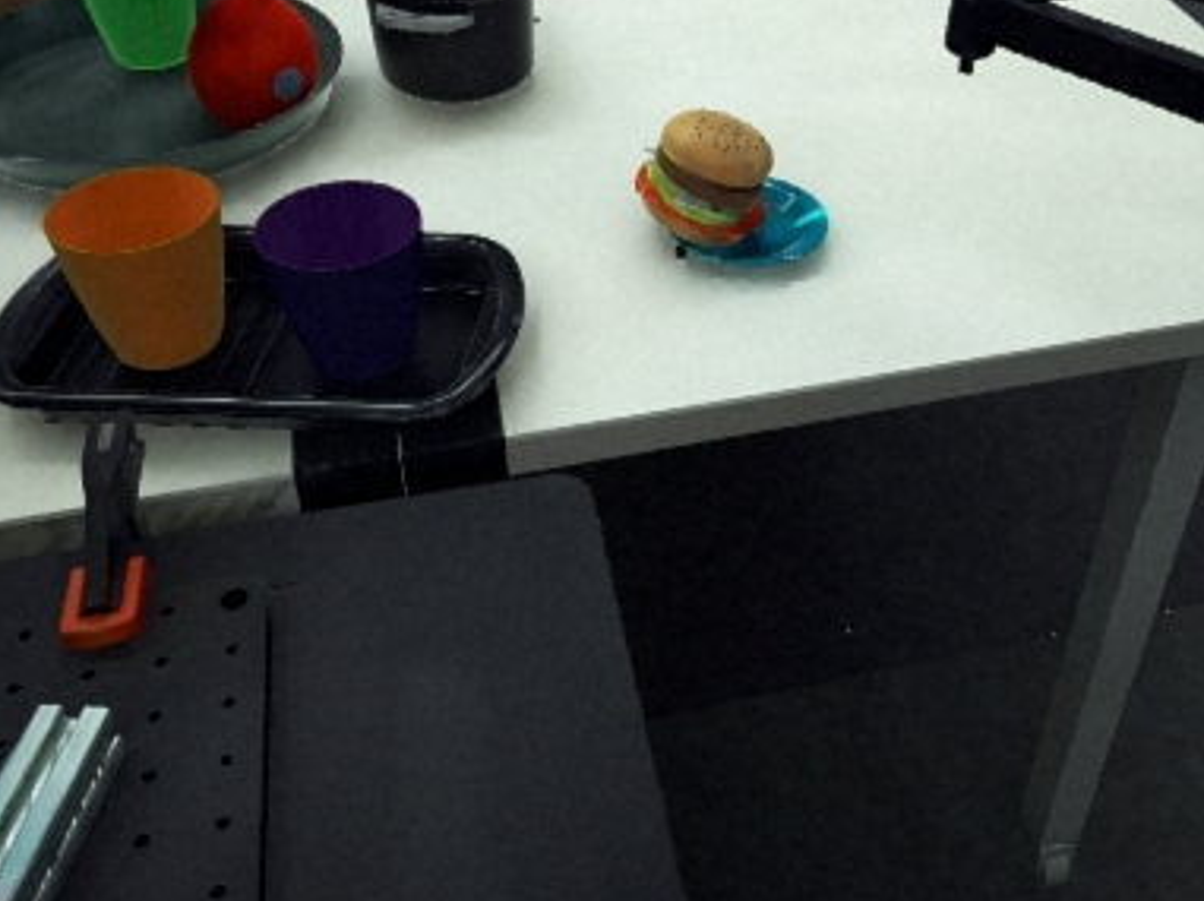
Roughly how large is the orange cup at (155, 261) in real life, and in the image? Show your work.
Real span ~ 10.2 cm
Edge pixels: (111, 173), (202, 355)
Span in the image = sqrt((202 - 111)**2 + (355 - 173)**2) = 203 px
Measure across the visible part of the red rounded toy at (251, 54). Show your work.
Real span ~ 8.0 cm
Edge pixels: (193, 84), (309, 26)
Span in the image = sqrt((309 - 193)**2 + (84 - 26)**2) = 130 px
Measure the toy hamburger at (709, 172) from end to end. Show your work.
Real span ~ 7.5 cm
Edge pixels: (684, 239), (730, 117)
Span in the image = sqrt((730 - 684)**2 + (239 - 117)**2) = 130 px
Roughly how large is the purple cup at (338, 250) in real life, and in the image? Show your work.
Real span ~ 10.1 cm
Edge pixels: (338, 180), (338, 378)
Span in the image = 378 - 180 = 198 px
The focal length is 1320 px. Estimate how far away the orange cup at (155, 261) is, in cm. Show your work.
Depth = focal length * real span / span in the image = 1320 * 10.2 / 203 = 66.3 cm
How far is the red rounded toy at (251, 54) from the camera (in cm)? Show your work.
Depth = focal length * real span / span in the image = 1320 * 8.0 / 130 = 81.2 cm
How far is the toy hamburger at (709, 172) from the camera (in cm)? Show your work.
Depth = focal length * real span / span in the image = 1320 * 7.5 / 130 = 76.2 cm
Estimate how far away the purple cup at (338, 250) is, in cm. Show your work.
Depth = focal length * real span / span in the image = 1320 * 10.1 / 198 = 67.3 cm
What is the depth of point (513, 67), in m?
0.910
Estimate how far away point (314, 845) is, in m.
0.465
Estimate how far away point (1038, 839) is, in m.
1.249
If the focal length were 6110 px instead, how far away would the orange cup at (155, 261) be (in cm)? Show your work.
Depth = focal length * real span / span in the image = 6110 * 10.2 / 203 = 307.0 cm
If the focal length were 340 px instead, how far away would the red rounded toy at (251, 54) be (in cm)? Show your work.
Depth = focal length * real span / span in the image = 340 * 8.0 / 130 = 20.9 cm
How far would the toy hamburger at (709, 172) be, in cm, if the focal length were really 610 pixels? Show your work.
Depth = focal length * real span / span in the image = 610 * 7.5 / 130 = 35.2 cm
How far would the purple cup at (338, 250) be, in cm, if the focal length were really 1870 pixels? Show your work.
Depth = focal length * real span / span in the image = 1870 * 10.1 / 198 = 95.4 cm
